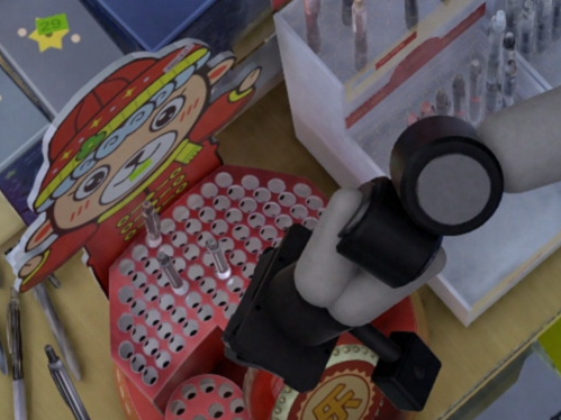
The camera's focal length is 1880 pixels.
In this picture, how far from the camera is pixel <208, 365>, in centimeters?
around 159 centimeters
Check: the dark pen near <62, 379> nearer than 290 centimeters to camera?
yes
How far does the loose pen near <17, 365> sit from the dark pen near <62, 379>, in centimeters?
around 28 centimeters
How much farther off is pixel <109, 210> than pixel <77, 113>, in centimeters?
around 21 centimeters
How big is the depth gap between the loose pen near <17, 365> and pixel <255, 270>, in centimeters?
around 37 centimeters
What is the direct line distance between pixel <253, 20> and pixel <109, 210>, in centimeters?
around 19 centimeters
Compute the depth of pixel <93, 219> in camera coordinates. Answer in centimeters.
around 140 centimeters
